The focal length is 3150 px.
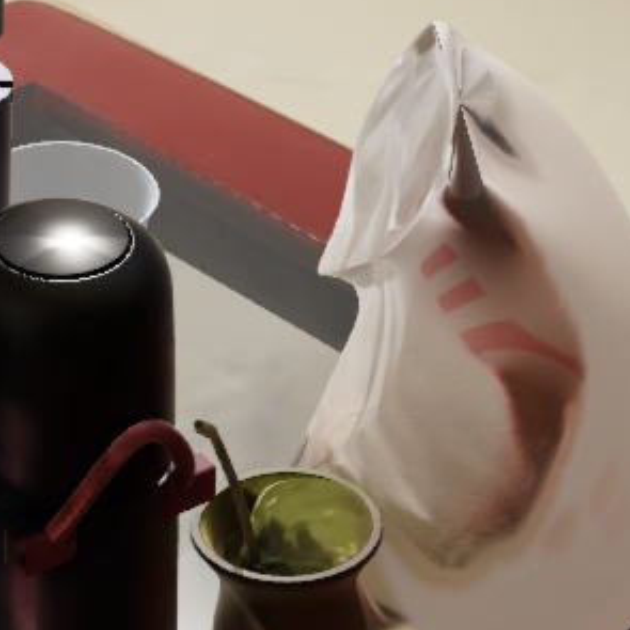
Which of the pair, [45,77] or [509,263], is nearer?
[509,263]

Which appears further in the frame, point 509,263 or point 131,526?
point 509,263

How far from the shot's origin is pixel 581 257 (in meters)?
1.61

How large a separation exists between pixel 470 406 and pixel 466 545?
70 mm

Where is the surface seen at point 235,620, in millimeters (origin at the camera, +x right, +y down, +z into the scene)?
(-39, 152, 1567)

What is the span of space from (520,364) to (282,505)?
0.454ft

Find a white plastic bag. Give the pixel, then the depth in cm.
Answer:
(453, 240), 158.2 cm

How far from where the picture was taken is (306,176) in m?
2.07

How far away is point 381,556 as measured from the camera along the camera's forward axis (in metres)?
1.60

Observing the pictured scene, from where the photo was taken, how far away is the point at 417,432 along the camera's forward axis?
158.3 cm

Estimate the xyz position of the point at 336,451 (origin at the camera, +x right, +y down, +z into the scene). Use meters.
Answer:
(0.011, 0.069, 1.603)

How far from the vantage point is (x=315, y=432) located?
164.5 centimetres

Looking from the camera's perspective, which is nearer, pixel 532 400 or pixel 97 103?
pixel 532 400

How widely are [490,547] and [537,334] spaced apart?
110 millimetres

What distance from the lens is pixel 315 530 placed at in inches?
61.32

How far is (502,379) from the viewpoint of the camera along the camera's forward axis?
5.197 feet

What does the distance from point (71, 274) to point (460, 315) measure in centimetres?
28.0

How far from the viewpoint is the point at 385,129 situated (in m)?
1.68
